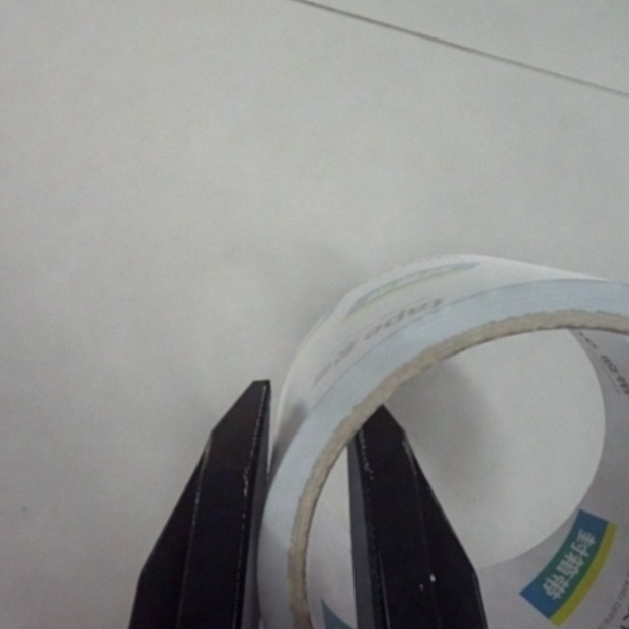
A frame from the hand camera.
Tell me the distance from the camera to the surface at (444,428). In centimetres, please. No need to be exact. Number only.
20

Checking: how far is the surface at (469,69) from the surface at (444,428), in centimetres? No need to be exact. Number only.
14

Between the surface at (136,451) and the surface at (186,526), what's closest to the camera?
surface at (186,526)

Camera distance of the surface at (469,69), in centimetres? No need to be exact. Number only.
22

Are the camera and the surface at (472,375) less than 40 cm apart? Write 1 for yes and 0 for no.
1

